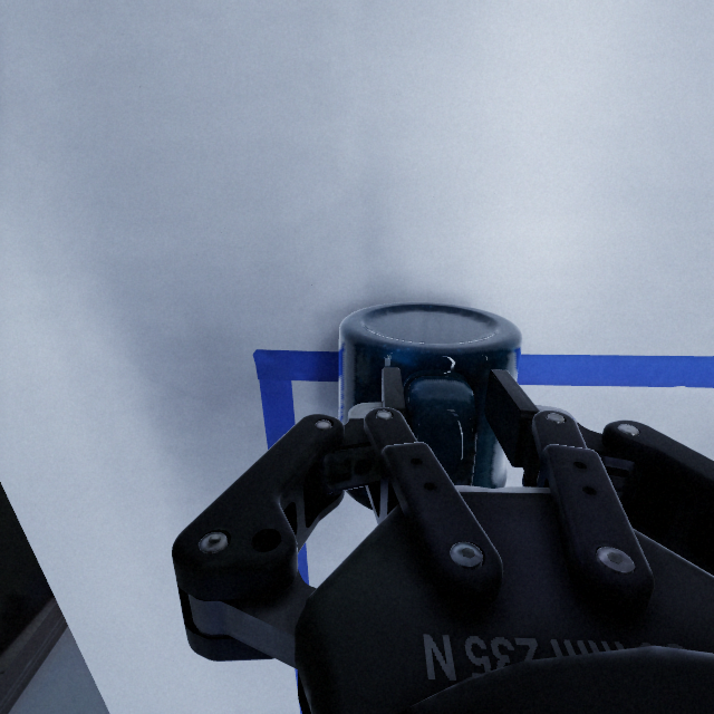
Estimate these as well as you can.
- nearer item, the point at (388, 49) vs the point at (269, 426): point at (388, 49)
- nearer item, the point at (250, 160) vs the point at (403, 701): point at (403, 701)
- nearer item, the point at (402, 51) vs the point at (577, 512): point at (577, 512)
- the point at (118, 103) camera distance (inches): 8.8
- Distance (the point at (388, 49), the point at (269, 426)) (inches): 9.8
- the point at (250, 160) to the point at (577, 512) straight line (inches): 9.3
